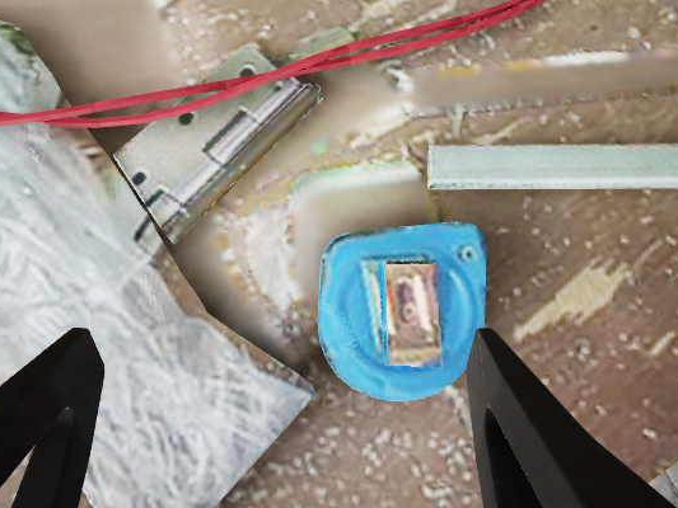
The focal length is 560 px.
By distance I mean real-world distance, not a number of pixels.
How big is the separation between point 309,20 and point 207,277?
10.6 cm

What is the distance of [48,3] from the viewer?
0.218 meters

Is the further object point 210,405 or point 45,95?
point 45,95

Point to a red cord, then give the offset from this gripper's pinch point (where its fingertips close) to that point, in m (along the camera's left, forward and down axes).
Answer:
(509,10), offset (-0.074, 0.096, -0.109)

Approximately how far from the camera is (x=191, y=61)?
21.4 centimetres

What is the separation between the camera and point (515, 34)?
0.714 ft

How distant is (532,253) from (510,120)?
5.1cm

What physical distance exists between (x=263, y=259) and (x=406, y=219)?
5.3 centimetres

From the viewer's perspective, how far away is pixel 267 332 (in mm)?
195

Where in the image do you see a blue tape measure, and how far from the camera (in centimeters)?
[403, 299], 17.1 centimeters

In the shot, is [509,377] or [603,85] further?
[603,85]

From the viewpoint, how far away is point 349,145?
0.684 feet

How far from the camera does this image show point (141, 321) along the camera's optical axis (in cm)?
17.8

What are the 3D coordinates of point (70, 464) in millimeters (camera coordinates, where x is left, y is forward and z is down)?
(49, 103, 39)

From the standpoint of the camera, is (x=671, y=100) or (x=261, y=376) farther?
(x=671, y=100)

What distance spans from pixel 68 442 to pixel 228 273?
10.1cm

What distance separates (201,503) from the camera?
16.9cm

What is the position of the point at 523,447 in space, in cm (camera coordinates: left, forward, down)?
(-2.8, 8.6, 2.9)

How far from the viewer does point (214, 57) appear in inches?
8.43
